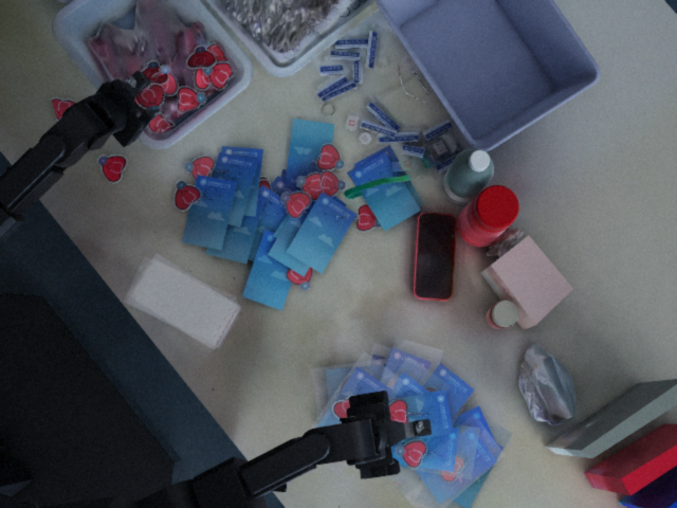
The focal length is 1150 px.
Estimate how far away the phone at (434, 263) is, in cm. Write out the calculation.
Real size ≈ 16.7 cm
Opposite edges: (432, 300), (437, 212)
Size in the image = sqrt((437 - 432)^2 + (300 - 212)^2) = 88 px
Depth = focal length * real size / size in the image = 1150 * 16.7 / 88 = 218.2 cm
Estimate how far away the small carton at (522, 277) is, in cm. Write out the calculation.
Real size ≈ 13.0 cm
Opposite edges: (504, 254), (549, 311)
Size in the image = sqrt((549 - 504)^2 + (311 - 254)^2) = 73 px
Depth = focal length * real size / size in the image = 1150 * 13.0 / 73 = 204.8 cm
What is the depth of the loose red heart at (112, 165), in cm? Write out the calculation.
Real size ≈ 5.5 cm
Opposite edges: (112, 154), (112, 183)
Size in the image = 183 - 154 = 29 px
Depth = focal length * real size / size in the image = 1150 * 5.5 / 29 = 218.1 cm
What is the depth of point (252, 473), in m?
1.813
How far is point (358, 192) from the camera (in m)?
2.104
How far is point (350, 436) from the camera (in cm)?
179.8
